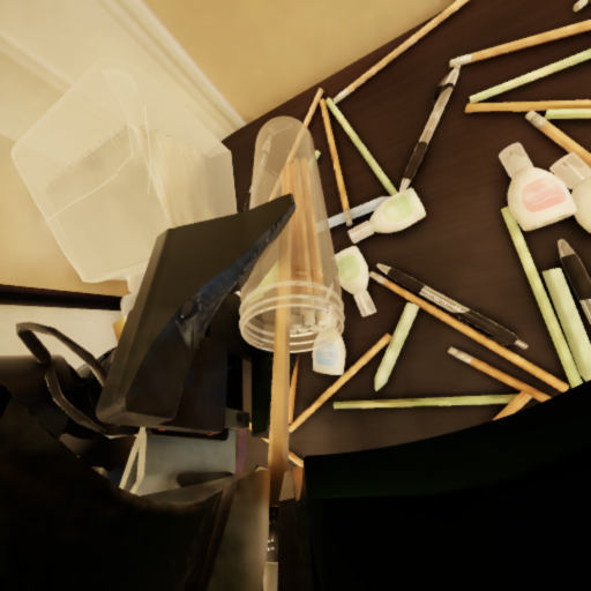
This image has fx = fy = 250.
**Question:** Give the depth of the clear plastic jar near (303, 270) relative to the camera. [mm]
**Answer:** 116 millimetres.

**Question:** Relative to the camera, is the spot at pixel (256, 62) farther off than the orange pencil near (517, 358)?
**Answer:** Yes.

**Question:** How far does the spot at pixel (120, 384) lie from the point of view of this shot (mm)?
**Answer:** 87 millimetres.

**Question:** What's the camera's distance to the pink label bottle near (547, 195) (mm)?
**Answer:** 207 millimetres.

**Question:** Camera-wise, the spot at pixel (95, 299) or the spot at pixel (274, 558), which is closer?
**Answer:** The spot at pixel (274, 558).

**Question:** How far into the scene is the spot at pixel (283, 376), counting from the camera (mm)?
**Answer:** 103 millimetres.

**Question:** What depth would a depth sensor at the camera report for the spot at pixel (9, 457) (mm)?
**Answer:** 11 millimetres.

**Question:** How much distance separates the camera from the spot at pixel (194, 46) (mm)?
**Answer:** 298 millimetres.

